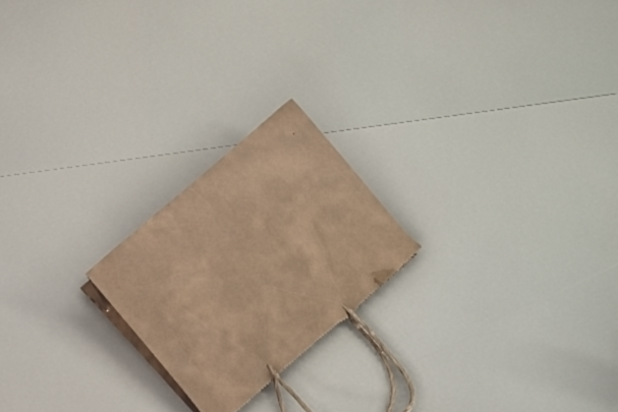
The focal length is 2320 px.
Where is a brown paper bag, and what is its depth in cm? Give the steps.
Location: (229, 320)
Opposite edges: (182, 399), (392, 216)
Apparent size = √((392 - 182)² + (399 - 216)²) = 279 px
Real size ≈ 20.9 cm
Distance = focal length · real size / apparent size = 2320 · 20.9 / 279 = 173.8 cm
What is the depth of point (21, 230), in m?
1.772
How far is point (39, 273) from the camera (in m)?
1.762
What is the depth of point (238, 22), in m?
1.812
